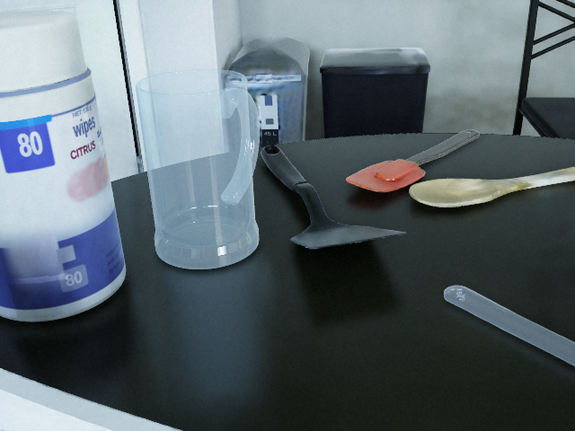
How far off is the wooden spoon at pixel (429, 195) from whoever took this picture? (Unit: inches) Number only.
24.4
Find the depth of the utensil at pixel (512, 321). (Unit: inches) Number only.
16.6
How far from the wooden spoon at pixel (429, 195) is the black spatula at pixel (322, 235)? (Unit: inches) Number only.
5.8
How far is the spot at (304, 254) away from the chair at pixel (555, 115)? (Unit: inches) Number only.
62.8
